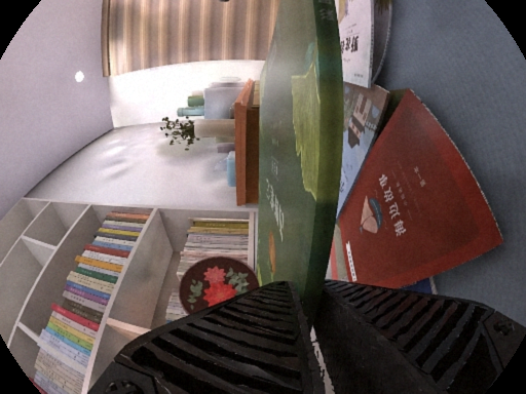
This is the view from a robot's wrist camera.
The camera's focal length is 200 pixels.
Check whether the red book at column 418, row 215 sits less than 0.07m away from the jaw tips. Reply YES or NO.
Answer:
NO
